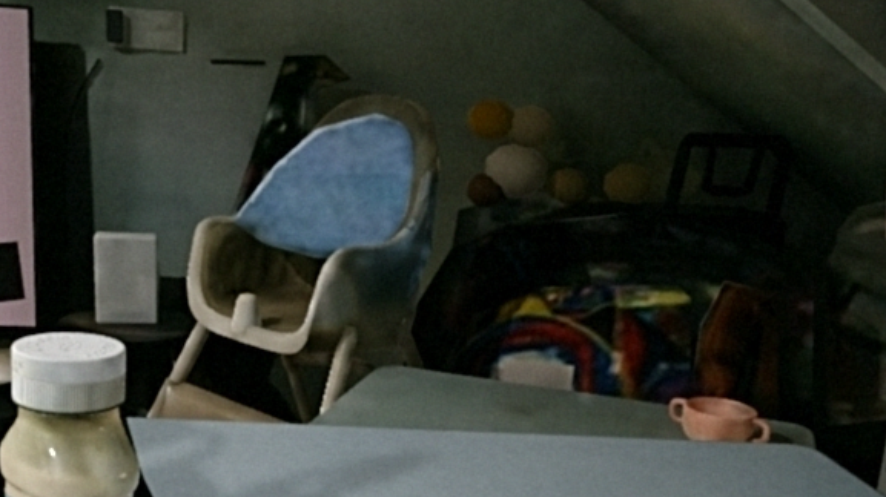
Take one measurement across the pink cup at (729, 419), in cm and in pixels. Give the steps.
Actual size ~ 14.5 cm
Edges: (671, 417), (764, 421)
Size in the image = sqrt((764 - 671)**2 + (421 - 417)**2) = 93 px
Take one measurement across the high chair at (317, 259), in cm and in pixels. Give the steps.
Actual size ~ 43.5 cm
Edges: (192, 251), (423, 267)
Size in the image = sqrt((423 - 192)**2 + (267 - 251)**2) = 232 px
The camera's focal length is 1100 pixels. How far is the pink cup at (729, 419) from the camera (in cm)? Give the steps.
Distance = focal length * actual size / size in the image = 1100 * 14.5 / 93 = 171.5 cm
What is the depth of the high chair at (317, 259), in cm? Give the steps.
Distance = focal length * actual size / size in the image = 1100 * 43.5 / 232 = 206.2 cm
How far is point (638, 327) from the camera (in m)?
2.048
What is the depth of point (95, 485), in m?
0.393
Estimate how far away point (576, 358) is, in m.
2.067
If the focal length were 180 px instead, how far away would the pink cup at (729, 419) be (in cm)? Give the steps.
Distance = focal length * actual size / size in the image = 180 * 14.5 / 93 = 28.1 cm
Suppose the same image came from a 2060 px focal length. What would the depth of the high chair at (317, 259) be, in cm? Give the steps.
Distance = focal length * actual size / size in the image = 2060 * 43.5 / 232 = 386.2 cm
